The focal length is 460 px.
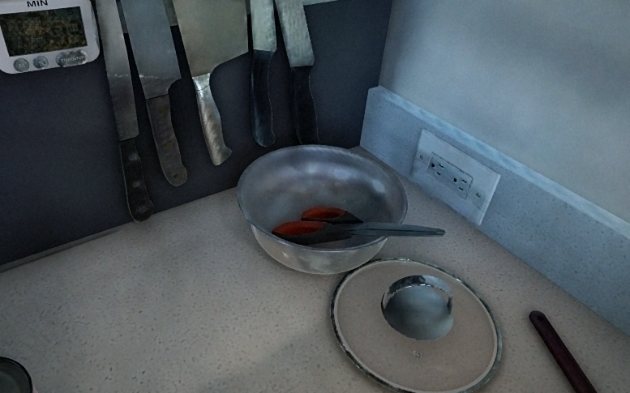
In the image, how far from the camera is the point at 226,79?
1.776ft

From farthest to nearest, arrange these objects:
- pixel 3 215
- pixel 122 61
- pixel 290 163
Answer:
1. pixel 290 163
2. pixel 3 215
3. pixel 122 61

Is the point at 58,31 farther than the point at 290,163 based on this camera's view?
No

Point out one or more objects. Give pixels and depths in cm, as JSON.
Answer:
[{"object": "kitchen timer", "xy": [62, 36], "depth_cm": 38.1}, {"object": "carving knife", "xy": [263, 106], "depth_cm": 57.0}, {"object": "pot lid", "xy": [380, 312], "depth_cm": 47.1}, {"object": "cleaver", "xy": [212, 32], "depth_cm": 48.0}]

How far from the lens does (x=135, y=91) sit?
483 millimetres

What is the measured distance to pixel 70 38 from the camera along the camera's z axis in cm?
38.6

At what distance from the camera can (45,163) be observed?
46.6cm

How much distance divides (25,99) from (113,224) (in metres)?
0.190

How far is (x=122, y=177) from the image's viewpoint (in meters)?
0.531

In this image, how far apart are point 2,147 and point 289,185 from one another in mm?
329

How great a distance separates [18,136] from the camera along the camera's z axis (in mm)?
436

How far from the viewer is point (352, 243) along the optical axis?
57.3 cm

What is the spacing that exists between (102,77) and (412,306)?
39.2 centimetres

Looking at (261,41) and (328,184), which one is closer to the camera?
(261,41)

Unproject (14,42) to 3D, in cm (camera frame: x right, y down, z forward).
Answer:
(-24.7, -12.7, 36.2)

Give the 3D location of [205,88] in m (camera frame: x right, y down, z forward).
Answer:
(-0.122, -0.121, 0.506)

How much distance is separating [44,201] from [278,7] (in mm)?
338

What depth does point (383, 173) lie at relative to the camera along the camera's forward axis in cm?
57.9
